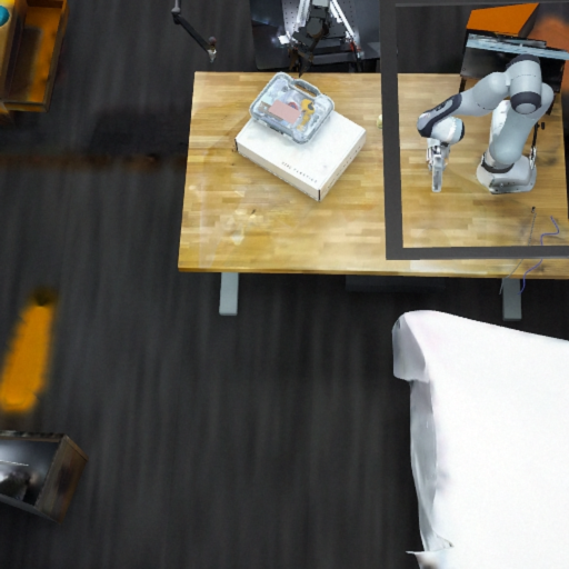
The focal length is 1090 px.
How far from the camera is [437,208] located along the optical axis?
171.36 inches

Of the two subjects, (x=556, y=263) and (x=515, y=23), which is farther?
(x=515, y=23)

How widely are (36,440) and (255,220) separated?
4.137 feet

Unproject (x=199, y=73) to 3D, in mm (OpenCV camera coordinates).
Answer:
(-362, -897, 4637)

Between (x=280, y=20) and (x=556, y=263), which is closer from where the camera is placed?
(x=556, y=263)

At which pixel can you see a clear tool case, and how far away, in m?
(302, 119), 4.313 m

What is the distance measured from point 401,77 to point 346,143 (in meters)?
0.460

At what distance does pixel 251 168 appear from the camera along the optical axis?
14.624 ft

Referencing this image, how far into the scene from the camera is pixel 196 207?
14.445 feet

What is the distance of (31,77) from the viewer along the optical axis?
5331 millimetres

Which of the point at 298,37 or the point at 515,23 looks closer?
the point at 298,37

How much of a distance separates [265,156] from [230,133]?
249mm

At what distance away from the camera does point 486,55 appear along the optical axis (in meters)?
4.378

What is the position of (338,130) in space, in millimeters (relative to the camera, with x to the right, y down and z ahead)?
(217, -619, 4378)

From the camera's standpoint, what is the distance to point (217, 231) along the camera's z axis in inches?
171.58

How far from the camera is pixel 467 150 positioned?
14.577ft

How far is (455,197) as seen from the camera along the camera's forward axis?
4.367 meters

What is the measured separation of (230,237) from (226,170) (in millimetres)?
301
